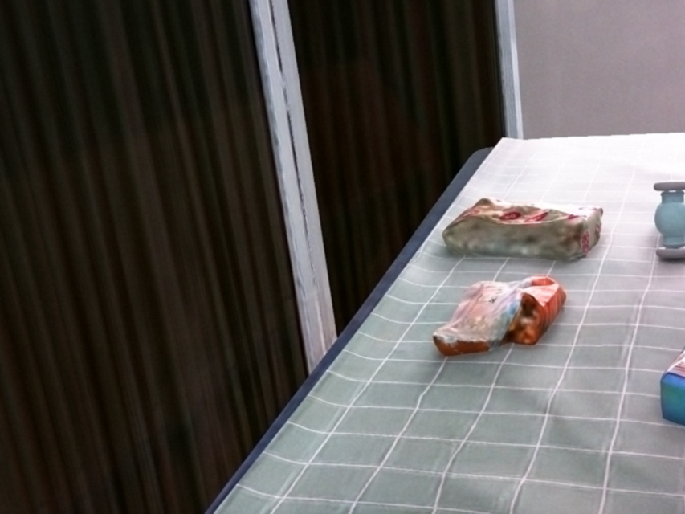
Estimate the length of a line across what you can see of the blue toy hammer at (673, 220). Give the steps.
Real span ≈ 7.2 cm
Opposite edges: (672, 180), (674, 257)
Span in the image = √((674 - 672)² + (257 - 180)²) = 77 px
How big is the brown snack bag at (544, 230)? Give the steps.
Real span ≈ 15.0 cm
Opposite edges: (450, 223), (599, 235)
Span in the image = √((599 - 450)² + (235 - 223)²) = 149 px
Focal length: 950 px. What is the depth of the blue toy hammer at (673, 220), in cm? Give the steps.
Distance = focal length · real span / span in the image = 950 · 7.2 / 77 = 88.8 cm
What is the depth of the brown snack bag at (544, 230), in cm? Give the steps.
Distance = focal length · real span / span in the image = 950 · 15.0 / 149 = 95.6 cm
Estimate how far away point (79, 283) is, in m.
0.750
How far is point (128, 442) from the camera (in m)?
0.808
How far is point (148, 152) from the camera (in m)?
0.811
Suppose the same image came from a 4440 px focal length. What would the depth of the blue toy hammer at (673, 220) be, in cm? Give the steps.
Distance = focal length · real span / span in the image = 4440 · 7.2 / 77 = 415.2 cm
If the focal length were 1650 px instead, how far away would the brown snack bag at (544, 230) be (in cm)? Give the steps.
Distance = focal length · real span / span in the image = 1650 · 15.0 / 149 = 166.1 cm
